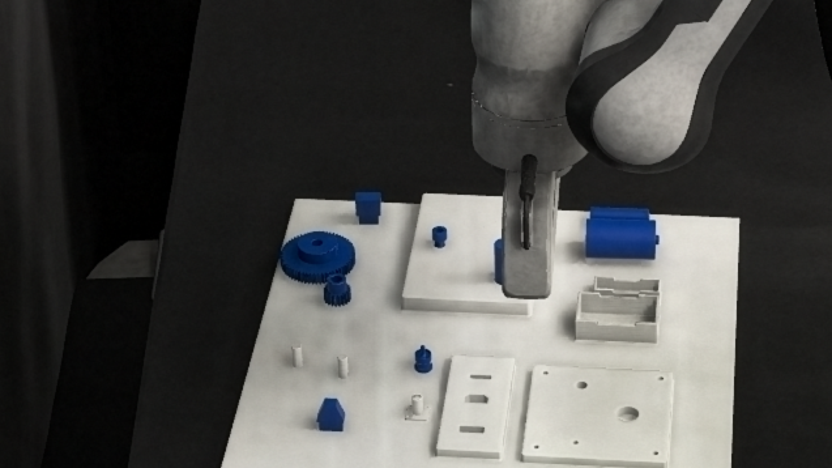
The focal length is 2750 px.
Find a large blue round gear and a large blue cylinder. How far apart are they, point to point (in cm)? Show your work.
Large blue round gear: pixel (295, 256), depth ≈ 229.0 cm
Large blue cylinder: pixel (614, 233), depth ≈ 228.2 cm
Offset in the image plane ≈ 26.6 cm
Depth offset = 229.0 - 228.2 = 0.8 cm
Total distance = sqrt(offset in the image plane^2 + depth offset^2) = sqrt(26.6^2 + 0.8^2) = 26.6 cm
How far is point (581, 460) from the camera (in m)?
2.07
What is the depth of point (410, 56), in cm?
259.0
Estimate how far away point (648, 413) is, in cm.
211.5
